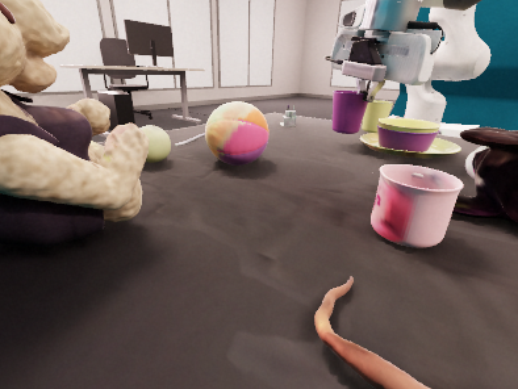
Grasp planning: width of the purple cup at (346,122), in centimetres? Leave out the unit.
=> 6.5
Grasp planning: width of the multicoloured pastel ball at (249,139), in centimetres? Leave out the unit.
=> 10.2
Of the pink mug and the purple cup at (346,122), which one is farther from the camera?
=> purple cup
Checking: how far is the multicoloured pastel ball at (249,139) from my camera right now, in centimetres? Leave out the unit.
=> 41.3
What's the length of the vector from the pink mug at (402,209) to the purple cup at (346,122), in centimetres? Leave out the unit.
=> 35.1
